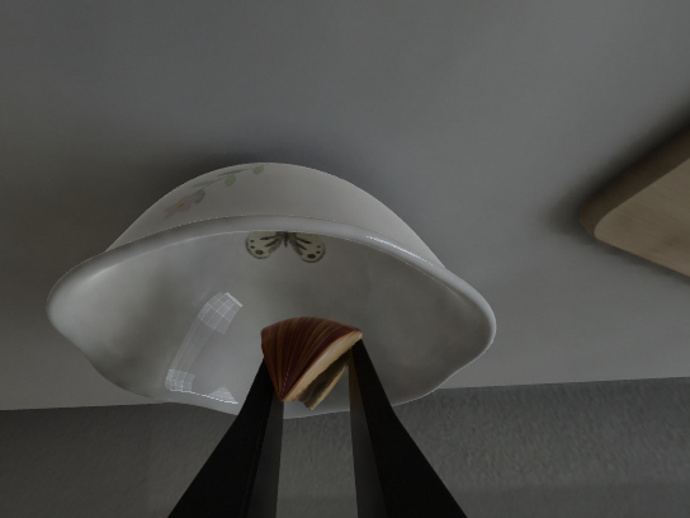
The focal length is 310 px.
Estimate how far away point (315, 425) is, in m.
0.283
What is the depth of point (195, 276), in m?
0.133
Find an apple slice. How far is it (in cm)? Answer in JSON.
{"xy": [316, 357], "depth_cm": 6.8}
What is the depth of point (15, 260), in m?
0.152
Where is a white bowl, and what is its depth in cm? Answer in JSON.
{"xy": [198, 249], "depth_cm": 12.8}
